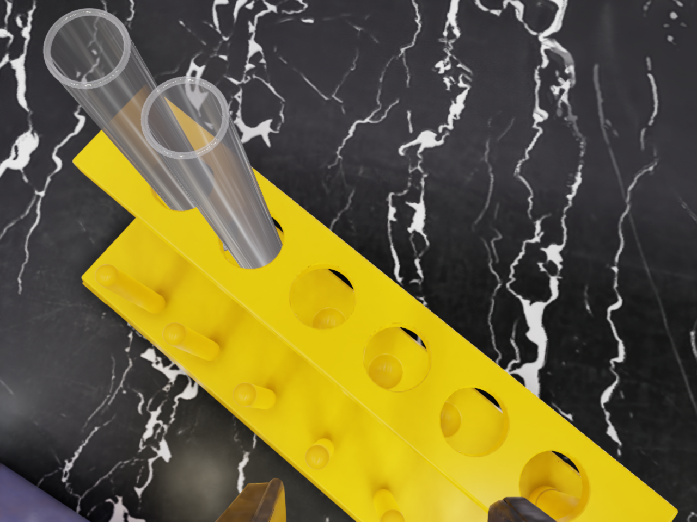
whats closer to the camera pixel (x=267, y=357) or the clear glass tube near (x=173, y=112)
the clear glass tube near (x=173, y=112)

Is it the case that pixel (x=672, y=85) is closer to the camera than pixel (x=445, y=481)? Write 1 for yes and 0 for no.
0

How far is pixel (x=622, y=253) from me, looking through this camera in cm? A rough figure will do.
about 34 cm

